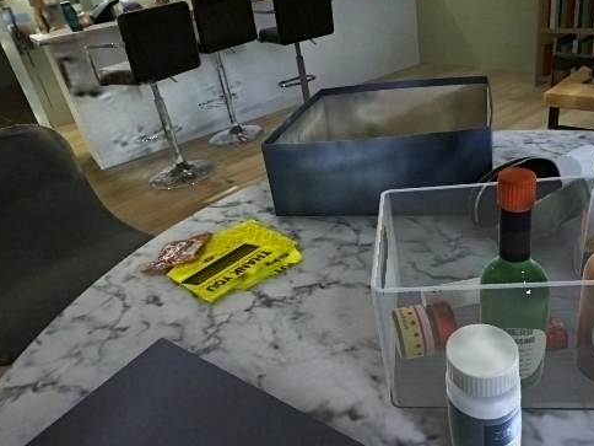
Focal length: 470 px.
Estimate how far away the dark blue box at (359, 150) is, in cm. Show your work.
Physical span ≈ 30.8 cm
Edges: (263, 161), (493, 137)
Span in pixels = √((493 - 263)² + (161 - 137)²) = 231 px
Distance = focal length · physical span / span in pixels = 470 · 30.8 / 231 = 62.7 cm
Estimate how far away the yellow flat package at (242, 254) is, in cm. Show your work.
Physical span ≈ 14.3 cm
Edges: (182, 285), (282, 235)
Span in pixels = √((282 - 182)² + (285 - 235)²) = 112 px
Distance = focal length · physical span / span in pixels = 470 · 14.3 / 112 = 60.0 cm
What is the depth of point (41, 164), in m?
1.272
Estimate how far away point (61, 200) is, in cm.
130.9
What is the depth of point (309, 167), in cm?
64.3
